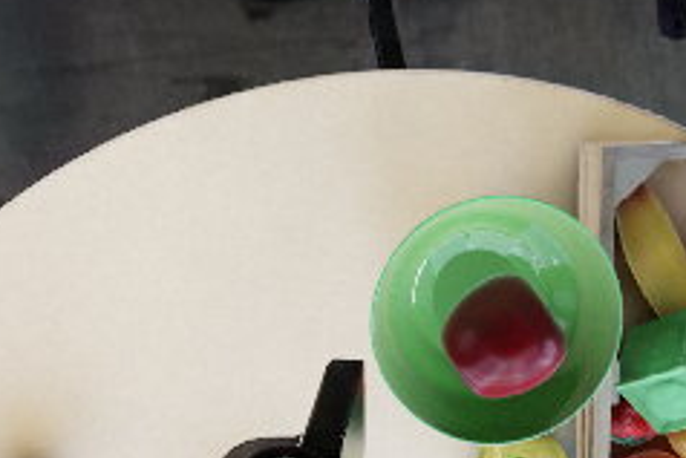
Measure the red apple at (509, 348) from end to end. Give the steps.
Physical size ≈ 7.2 cm
Edge pixels: (469, 290), (534, 385)
Size in the image = √((534 - 469)² + (385 - 290)²) = 115 px
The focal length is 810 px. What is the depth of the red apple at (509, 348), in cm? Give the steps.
Depth = focal length · physical size / size in the image = 810 · 7.2 / 115 = 50.7 cm
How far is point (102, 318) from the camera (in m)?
0.536
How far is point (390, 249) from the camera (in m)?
0.548
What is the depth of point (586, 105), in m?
0.539
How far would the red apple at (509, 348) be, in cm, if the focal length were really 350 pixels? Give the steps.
Depth = focal length · physical size / size in the image = 350 · 7.2 / 115 = 21.9 cm
